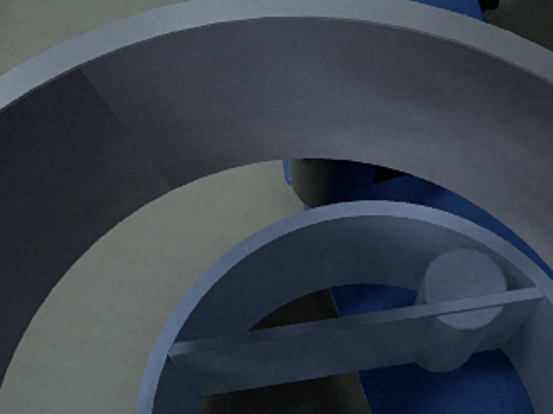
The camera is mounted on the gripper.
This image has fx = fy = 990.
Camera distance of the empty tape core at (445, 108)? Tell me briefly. The camera is separated from the empty tape core at (445, 108) by 93 mm.
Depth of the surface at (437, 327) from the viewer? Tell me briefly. The surface at (437, 327) is at a depth of 161 mm.
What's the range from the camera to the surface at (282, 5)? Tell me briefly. Seen from the camera, the surface at (282, 5) lies at a depth of 77 mm.
